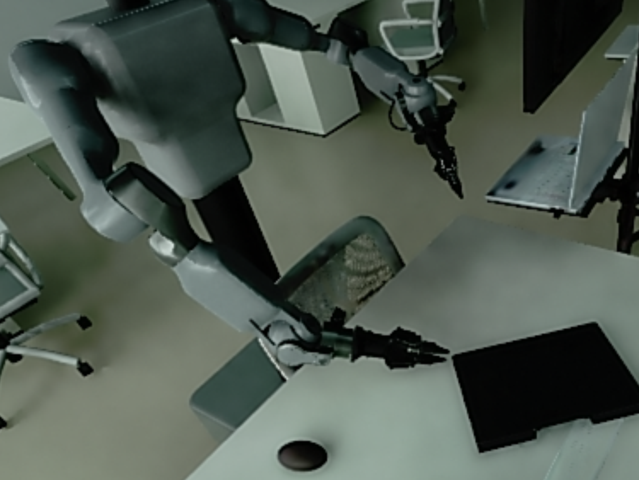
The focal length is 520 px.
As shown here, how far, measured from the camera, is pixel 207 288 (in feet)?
3.182

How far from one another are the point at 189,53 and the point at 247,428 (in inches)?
30.51

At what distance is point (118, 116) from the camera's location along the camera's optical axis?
1.202m

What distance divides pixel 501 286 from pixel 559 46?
21.11 inches

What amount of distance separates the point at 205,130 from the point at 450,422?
2.768 ft

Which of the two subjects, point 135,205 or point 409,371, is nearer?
point 135,205

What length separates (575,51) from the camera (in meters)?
0.998

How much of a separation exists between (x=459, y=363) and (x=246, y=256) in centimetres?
69.0

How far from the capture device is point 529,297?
1140mm

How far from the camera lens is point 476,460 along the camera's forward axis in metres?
0.847

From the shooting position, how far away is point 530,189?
126.9 centimetres

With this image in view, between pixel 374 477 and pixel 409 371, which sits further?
pixel 409 371

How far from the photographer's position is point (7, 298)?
2.310 metres

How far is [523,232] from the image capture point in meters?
1.347

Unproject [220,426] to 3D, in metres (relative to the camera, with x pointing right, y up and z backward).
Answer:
(-0.302, -0.606, -1.739)

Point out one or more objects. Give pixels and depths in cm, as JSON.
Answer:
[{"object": "mouse", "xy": [300, 455], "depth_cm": 93.7}, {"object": "black rectangular slab", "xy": [604, 385], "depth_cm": 85.7}]

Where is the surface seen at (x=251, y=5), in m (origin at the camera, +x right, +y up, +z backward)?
(-0.131, 0.520, -1.336)
